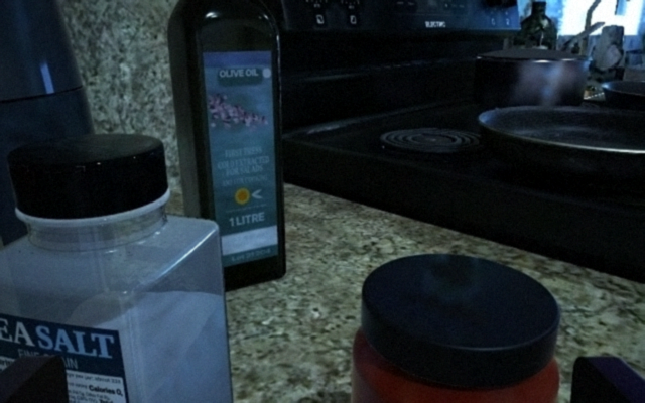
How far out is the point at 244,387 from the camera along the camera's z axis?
31.2cm

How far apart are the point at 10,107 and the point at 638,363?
428mm

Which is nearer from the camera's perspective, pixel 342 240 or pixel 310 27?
pixel 342 240

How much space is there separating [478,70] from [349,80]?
33.9cm

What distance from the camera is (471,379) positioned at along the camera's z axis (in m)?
0.148

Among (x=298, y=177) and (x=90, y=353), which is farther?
(x=298, y=177)

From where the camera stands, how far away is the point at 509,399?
0.497 feet

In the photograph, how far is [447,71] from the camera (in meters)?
1.031

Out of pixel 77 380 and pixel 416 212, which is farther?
pixel 416 212

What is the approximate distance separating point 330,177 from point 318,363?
366mm

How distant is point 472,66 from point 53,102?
0.947m

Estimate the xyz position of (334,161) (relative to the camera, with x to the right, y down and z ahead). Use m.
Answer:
(0.015, -0.052, 0.661)

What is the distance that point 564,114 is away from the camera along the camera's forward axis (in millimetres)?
704

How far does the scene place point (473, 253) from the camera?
497 millimetres

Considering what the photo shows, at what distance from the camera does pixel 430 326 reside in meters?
0.155

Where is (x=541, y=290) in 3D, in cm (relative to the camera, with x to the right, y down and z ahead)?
(7.6, 3.1, 17.6)

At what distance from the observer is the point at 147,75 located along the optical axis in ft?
2.128
